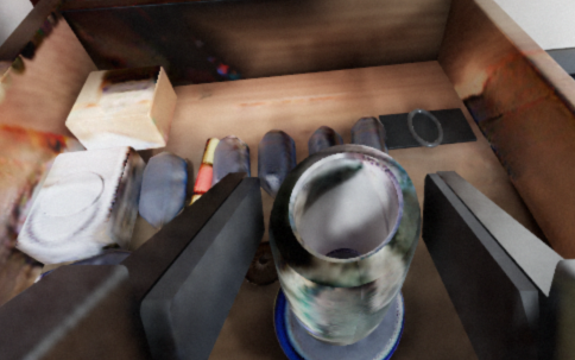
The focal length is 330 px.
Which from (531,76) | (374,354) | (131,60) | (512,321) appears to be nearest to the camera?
(512,321)

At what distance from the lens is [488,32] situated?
151mm

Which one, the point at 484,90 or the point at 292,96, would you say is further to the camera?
the point at 292,96

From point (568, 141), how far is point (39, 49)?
0.232 meters

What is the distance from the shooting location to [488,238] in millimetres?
41

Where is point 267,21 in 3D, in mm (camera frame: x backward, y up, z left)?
(-197, 91, 8)

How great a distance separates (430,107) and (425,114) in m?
0.013

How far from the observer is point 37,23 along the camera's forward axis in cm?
18.2

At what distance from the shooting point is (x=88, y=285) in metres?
0.033

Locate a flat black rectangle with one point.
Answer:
[411, 131]

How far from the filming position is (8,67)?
15.8cm

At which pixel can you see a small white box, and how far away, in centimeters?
(61, 223), 14.6 centimeters

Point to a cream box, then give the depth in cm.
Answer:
(122, 117), 17.7 cm

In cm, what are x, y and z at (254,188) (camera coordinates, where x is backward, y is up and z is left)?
(-7.2, -0.2, 0.6)

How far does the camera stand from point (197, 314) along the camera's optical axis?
44 millimetres

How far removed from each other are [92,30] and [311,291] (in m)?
0.203

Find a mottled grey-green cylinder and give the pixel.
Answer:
(333, 294)

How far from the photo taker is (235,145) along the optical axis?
6.60 inches

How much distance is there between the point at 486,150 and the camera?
0.527 feet

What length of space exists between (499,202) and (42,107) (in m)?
0.214

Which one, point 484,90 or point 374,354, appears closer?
point 374,354
